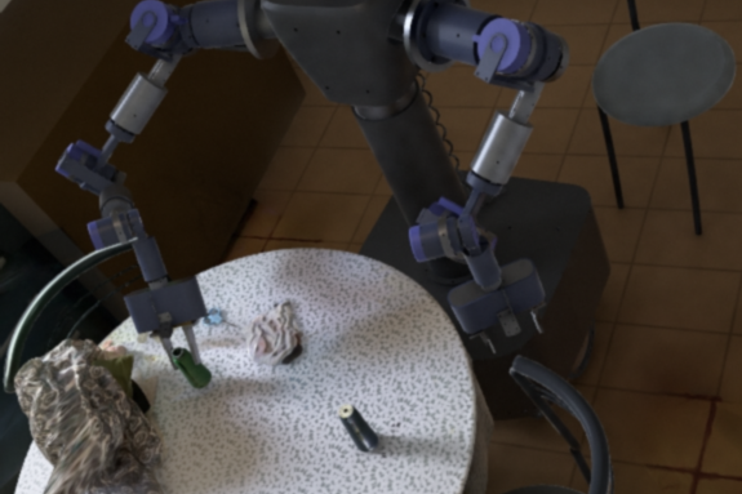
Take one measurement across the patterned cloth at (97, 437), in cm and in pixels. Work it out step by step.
Physical span ≈ 23.6 cm
Edges: (36, 445), (155, 431)
Span in the image = √((155 − 36)² + (445 − 431)²) = 120 px
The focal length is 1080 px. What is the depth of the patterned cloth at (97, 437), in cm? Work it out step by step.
Distance = focal length × physical span ÷ span in the image = 1080 × 23.6 ÷ 120 = 212.4 cm
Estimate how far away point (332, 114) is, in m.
3.96
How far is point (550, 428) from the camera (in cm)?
284.5
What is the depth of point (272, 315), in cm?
238.7
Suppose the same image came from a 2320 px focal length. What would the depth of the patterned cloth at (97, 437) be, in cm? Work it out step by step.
Distance = focal length × physical span ÷ span in the image = 2320 × 23.6 ÷ 120 = 456.3 cm
